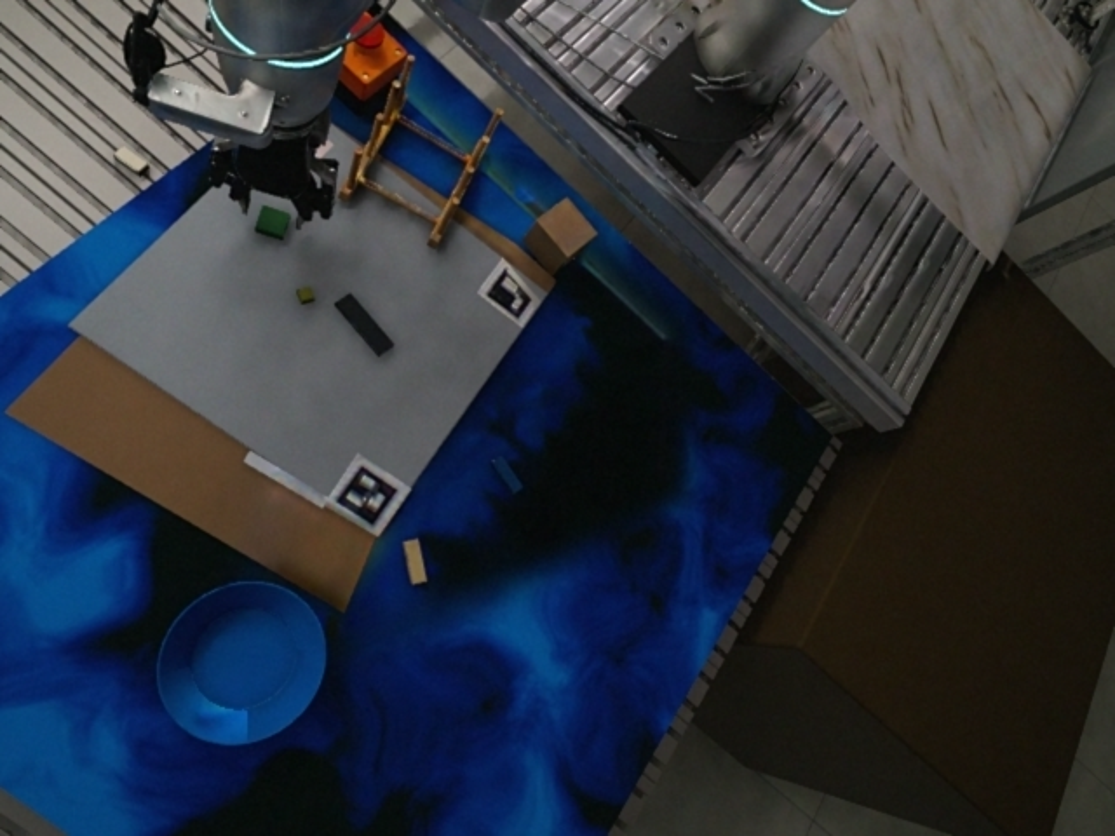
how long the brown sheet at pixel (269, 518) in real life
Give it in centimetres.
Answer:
37.6 cm
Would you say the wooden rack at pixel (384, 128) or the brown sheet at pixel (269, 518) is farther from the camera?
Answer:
the wooden rack
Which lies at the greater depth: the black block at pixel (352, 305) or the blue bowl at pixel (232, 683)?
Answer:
the black block
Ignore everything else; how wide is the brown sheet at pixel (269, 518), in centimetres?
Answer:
9.7 cm
